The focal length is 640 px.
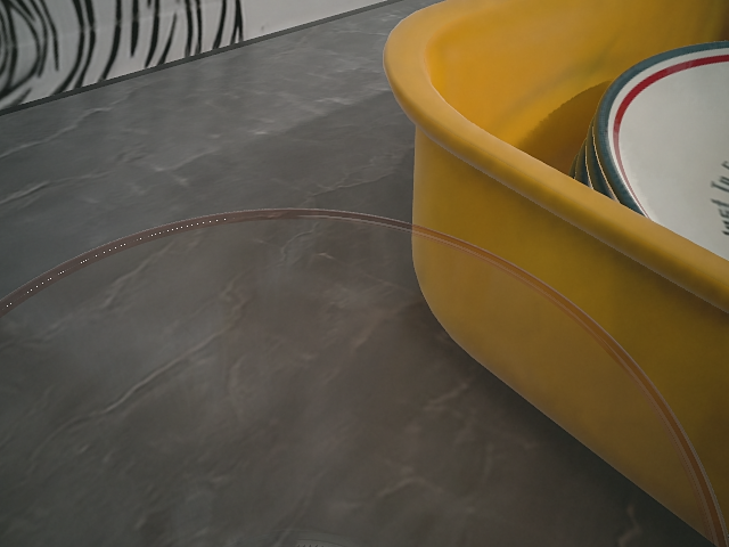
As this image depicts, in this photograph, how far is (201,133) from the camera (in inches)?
9.74

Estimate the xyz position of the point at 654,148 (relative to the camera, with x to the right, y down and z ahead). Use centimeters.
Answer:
(8.7, -3.7, 19.1)

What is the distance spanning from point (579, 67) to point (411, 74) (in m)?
0.11

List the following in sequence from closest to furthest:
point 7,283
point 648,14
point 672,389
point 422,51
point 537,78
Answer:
1. point 672,389
2. point 422,51
3. point 7,283
4. point 537,78
5. point 648,14

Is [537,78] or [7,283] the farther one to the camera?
[537,78]

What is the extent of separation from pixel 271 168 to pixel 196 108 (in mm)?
54

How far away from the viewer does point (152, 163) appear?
0.752 feet

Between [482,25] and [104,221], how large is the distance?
128 millimetres

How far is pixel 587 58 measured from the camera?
21.8cm

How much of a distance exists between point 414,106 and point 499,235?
0.03m

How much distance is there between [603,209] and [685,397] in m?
0.04

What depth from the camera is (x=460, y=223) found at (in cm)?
13.3

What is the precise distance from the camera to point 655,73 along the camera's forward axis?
0.693 ft

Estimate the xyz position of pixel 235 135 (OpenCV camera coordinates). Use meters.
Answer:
(-0.050, -0.054, 0.249)

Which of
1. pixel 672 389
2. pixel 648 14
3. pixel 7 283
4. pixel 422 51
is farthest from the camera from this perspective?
pixel 648 14

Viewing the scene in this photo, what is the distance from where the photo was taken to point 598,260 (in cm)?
10.9

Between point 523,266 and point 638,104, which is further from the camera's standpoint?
point 638,104

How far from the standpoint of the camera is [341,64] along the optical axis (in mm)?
306

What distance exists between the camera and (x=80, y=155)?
0.753 ft

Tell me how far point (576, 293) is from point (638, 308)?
0.01 m

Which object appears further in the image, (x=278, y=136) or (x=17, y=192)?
(x=278, y=136)

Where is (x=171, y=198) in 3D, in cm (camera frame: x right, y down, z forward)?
(-6.4, -2.5, 21.4)

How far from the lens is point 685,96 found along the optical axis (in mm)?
214
